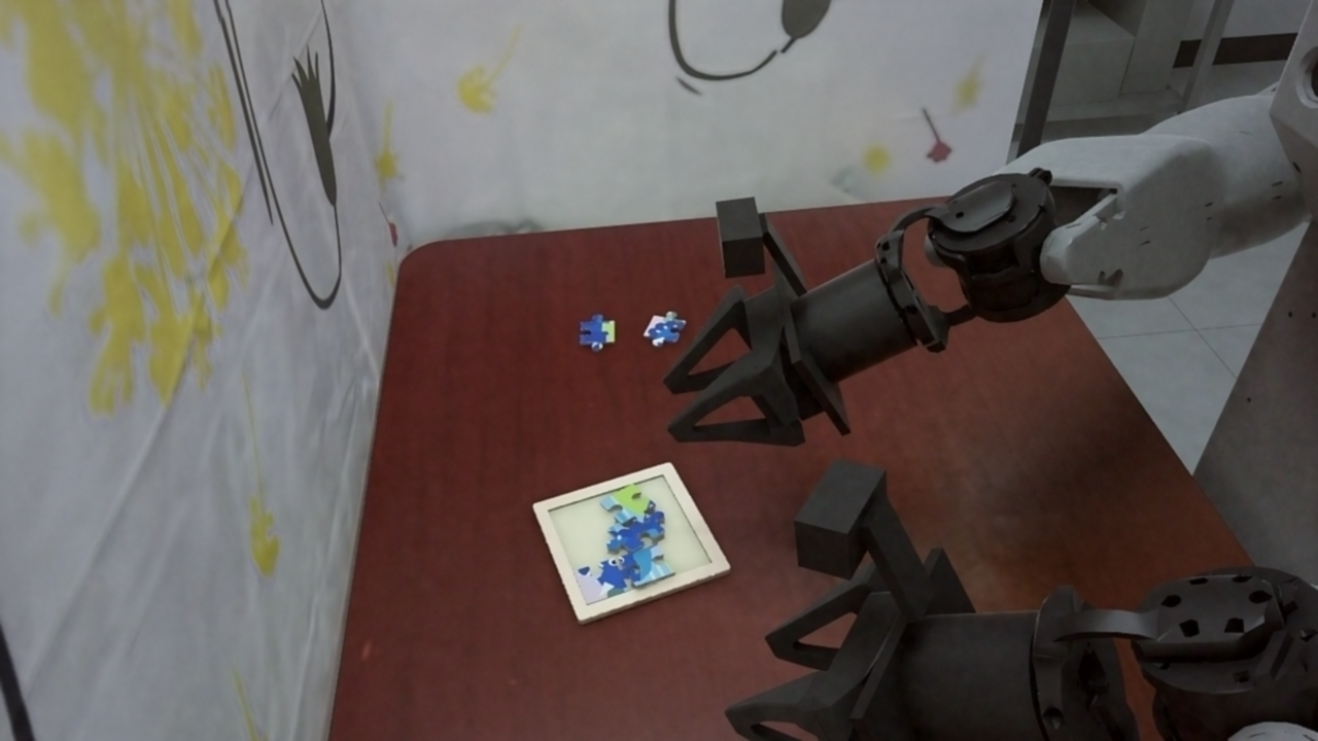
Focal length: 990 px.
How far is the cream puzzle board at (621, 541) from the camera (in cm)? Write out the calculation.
Real size ≈ 10.8 cm
Edges: (555, 565), (701, 514)
Apparent size = √((701 - 555)² + (565 - 514)²) = 155 px
Depth = focal length · real size / apparent size = 990 · 10.8 / 155 = 69.0 cm
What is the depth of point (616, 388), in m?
0.815
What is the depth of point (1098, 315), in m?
2.062
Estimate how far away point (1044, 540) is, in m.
0.682
